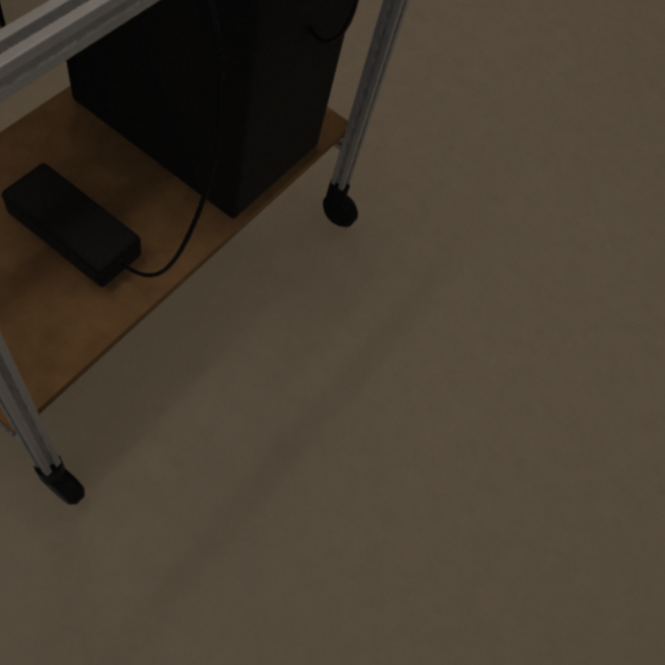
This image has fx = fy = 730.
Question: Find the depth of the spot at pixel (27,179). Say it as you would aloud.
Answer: seven hundred forty-four millimetres

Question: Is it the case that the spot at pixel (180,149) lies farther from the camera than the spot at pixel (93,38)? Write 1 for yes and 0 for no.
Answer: 1

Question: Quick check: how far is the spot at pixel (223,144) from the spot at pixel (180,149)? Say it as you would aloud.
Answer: seventy-seven millimetres

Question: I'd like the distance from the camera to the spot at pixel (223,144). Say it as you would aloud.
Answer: seven hundred twenty millimetres

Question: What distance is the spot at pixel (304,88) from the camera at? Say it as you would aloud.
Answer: seven hundred forty-one millimetres

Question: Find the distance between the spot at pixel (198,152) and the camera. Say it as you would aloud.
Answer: seven hundred fifty-seven millimetres

